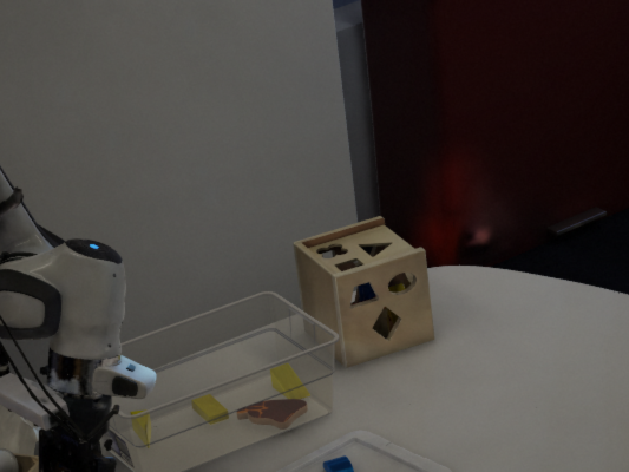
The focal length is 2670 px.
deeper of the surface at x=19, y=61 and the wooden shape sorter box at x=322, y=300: The surface at x=19, y=61.
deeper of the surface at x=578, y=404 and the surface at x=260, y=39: The surface at x=260, y=39.
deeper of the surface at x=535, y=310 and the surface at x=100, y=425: The surface at x=535, y=310.
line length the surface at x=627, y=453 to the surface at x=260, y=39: 1.8 metres.
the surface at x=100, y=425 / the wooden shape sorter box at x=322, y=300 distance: 0.6 metres.
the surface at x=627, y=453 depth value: 3.4 metres.
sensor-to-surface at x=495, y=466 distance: 3.4 metres.
